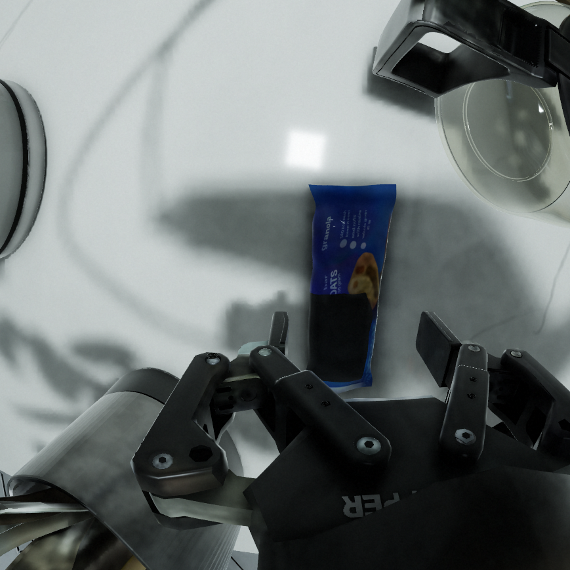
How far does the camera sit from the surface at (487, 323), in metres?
I'd estimate 0.217 metres.
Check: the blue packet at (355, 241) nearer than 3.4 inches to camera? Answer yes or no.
No.
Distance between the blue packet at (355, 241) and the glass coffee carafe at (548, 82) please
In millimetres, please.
Estimated: 134 millimetres.
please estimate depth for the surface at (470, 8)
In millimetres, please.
It's roughly 75 millimetres from the lens.
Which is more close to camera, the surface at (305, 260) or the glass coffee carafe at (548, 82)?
the glass coffee carafe at (548, 82)
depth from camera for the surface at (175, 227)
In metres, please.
0.203 metres.
